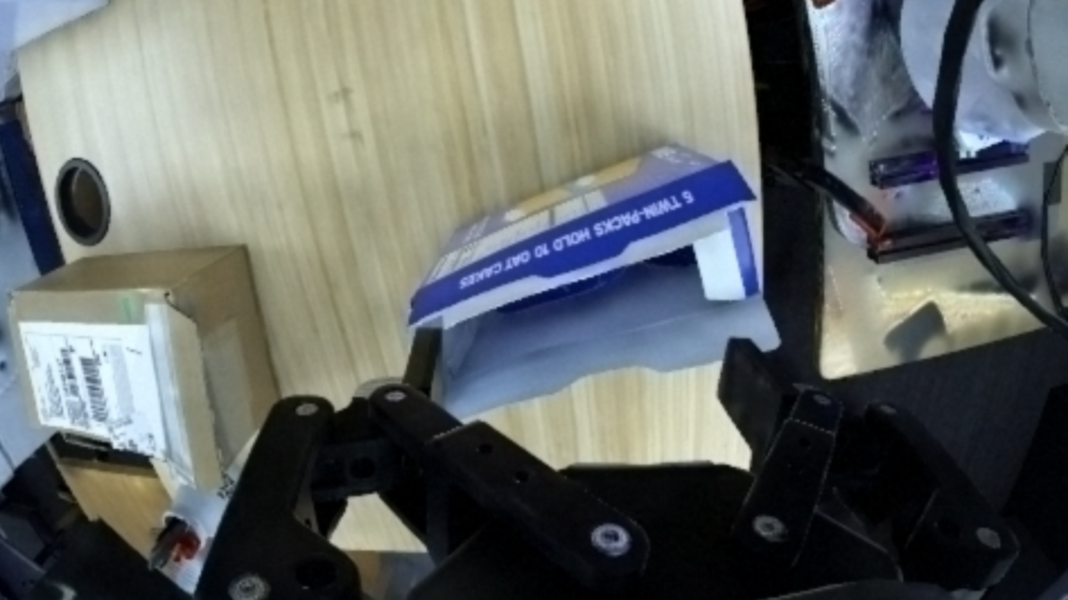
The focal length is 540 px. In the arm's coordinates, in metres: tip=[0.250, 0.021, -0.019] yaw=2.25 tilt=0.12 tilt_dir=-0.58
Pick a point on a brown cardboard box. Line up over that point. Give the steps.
Brown cardboard box: at (195, 362)
Going straight down, the gripper lands at: (577, 274)
Error right in the picture ≈ -0.249 m
Error up in the picture ≈ -0.100 m
Picture right, in the arm's axes = (cos(yaw), sin(yaw)) = (cos(2.25), sin(2.25)) = (-0.628, 0.778)
Picture up, in the arm's axes = (-sin(yaw), cos(yaw)) = (-0.778, -0.628)
Move = error right · picture right + error up · picture up = -0.249 · (-0.628, 0.778) + (-0.100) · (-0.778, -0.628) = (0.234, -0.131) m
New position = tip + move = (0.250, 0.021) + (0.234, -0.131) = (0.484, -0.110) m
Length of the move = √(0.234² + (-0.131)²) = 0.268 m
Lined up to begin with (within 0.02 m)? 0.268 ≥ 0.02, so no
